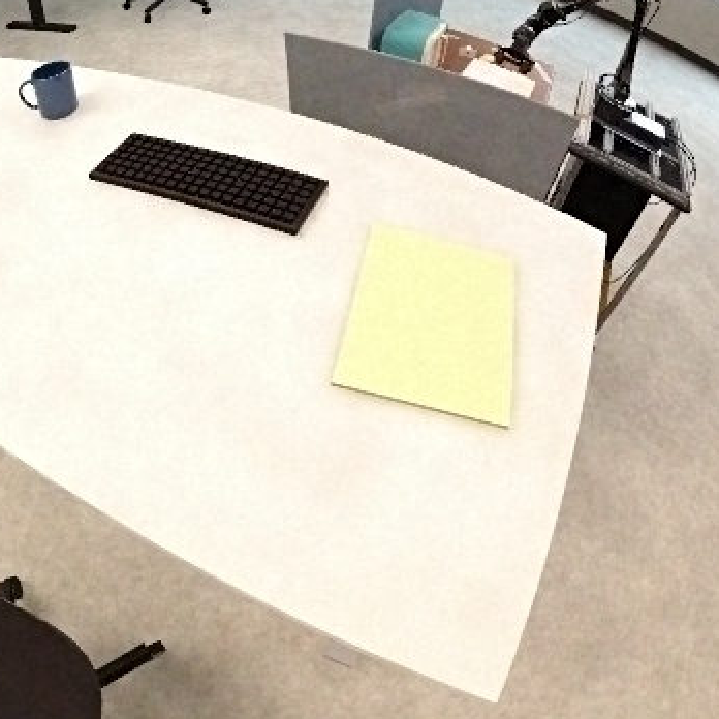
**What's the range from the camera to the blue mug at pixel (48, 96)?**
0.817 meters

**Point (182, 682) further away than the computer keyboard at pixel (193, 172)? Write 1 for yes and 0 for no.**
1

**depth from camera for point (548, 5)**
1.082 meters

**i need the depth for point (38, 354)**
0.581 meters

**The blue mug at pixel (48, 96) is how far from the computer keyboard at pixel (193, 172)?**
0.376 meters

